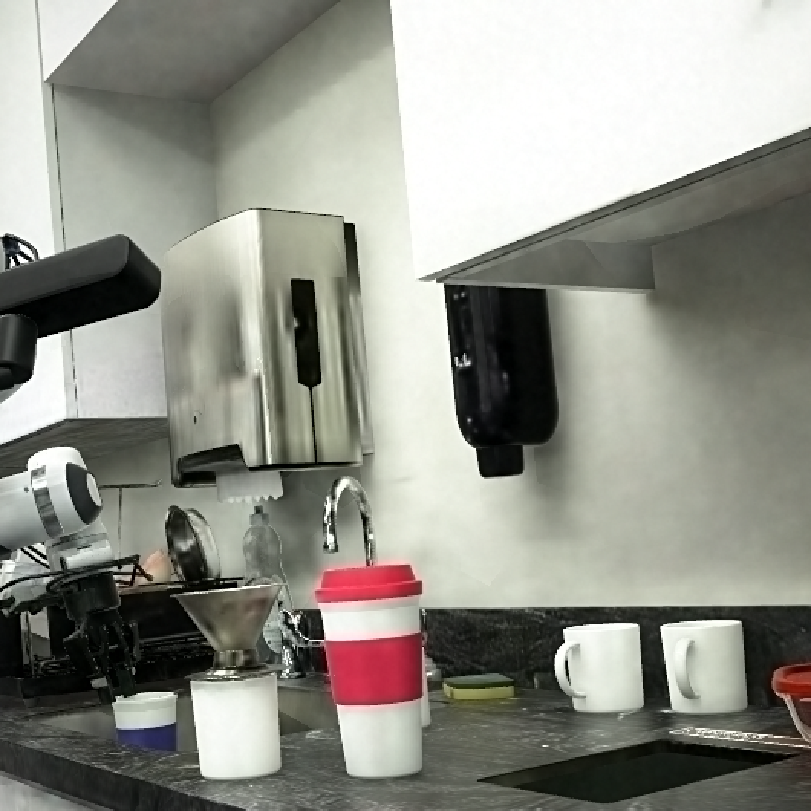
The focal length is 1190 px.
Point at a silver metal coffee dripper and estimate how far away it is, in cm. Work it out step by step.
Pixel: (228, 611)
Edge pixels: (228, 587), (238, 679)
Apparent size = √((238 - 228)² + (679 - 587)²) = 93 px
Real size ≈ 8.1 cm
Depth = focal length × real size / apparent size = 1190 × 8.1 / 93 = 103.6 cm
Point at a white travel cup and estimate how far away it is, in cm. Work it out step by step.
Pixel: (377, 729)
Edge pixels: (369, 599), (384, 778)
Apparent size = √((384 - 369)² + (778 - 599)²) = 180 px
Real size ≈ 15.2 cm
Depth = focal length × real size / apparent size = 1190 × 15.2 / 180 = 100.5 cm
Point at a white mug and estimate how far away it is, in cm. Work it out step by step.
Pixel: (609, 651)
Edge pixels: (555, 671), (641, 666)
Apparent size = √((641 - 555)² + (671 - 666)²) = 86 px
Real size ≈ 9.5 cm
Depth = focal length × real size / apparent size = 1190 × 9.5 / 86 = 131.5 cm
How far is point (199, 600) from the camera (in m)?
1.064
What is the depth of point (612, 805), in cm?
84.5
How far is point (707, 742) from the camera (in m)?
1.051
